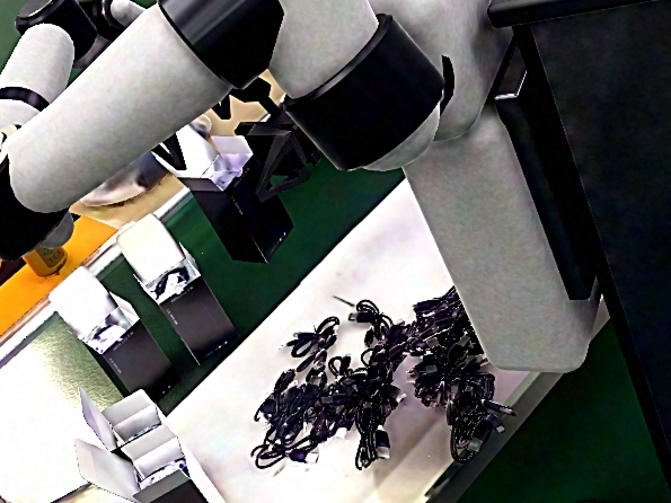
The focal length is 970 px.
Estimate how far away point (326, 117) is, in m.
0.636
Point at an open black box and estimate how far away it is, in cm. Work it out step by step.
Pixel: (261, 240)
Opposite edges: (203, 211), (261, 166)
Size in pixels = sqrt((261 - 203)^2 + (211 - 166)^2) = 73 px
Actual size: about 8.8 cm
Depth = focal length * actual size / size in pixels = 970 * 8.8 / 73 = 116.9 cm
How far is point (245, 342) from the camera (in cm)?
128.9
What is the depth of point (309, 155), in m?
1.185
